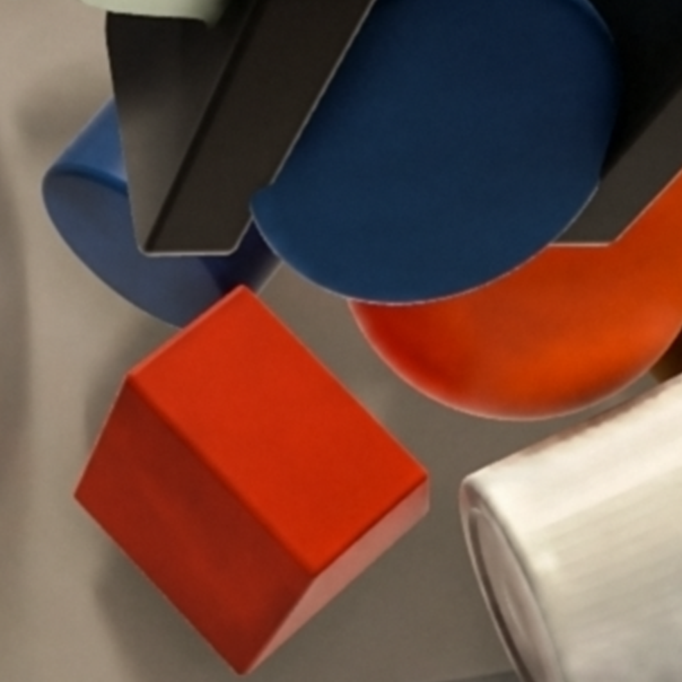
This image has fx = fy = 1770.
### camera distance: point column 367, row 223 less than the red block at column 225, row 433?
yes

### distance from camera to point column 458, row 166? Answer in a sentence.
The camera is 12.8 cm from point column 458, row 166.

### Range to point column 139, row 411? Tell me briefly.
Looks like 22.4 cm.

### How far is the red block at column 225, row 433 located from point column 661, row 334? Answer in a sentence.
It's about 5.9 cm.

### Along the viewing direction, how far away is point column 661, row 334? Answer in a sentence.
It's roughly 23.3 cm from the lens.

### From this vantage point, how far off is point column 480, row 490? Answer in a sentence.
It's 22.4 cm away.

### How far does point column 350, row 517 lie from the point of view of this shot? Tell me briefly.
Roughly 21.9 cm.

